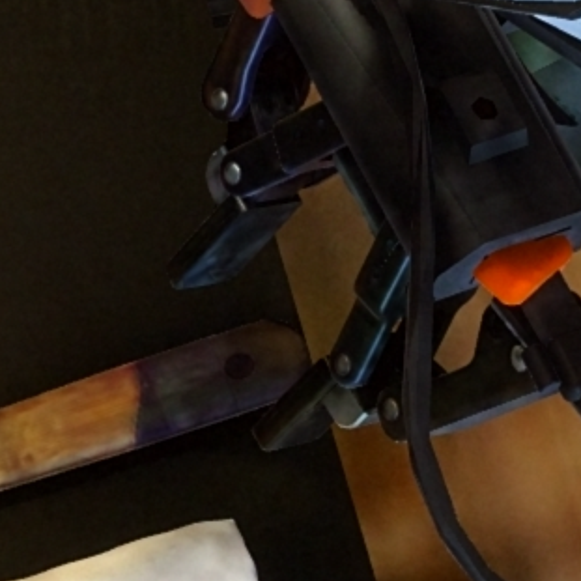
1. depth check: point (507, 516) beyond point (363, 380)?
Yes.
2. Which one's further back, point (290, 426) or point (566, 47)? Tell me briefly.
Looks like point (290, 426).
3. Distance of the wooden spoon at (189, 385) from the lens? Answer in a sentence.
The depth is 108.3 cm.
4. Of point (494, 73) and point (113, 428), which lies nearer to the camera? Tell me briefly.
Should be point (494, 73).
5. How far is point (253, 335) from where the picture was taken? Tell me briefly.
Maybe 109.3 cm.
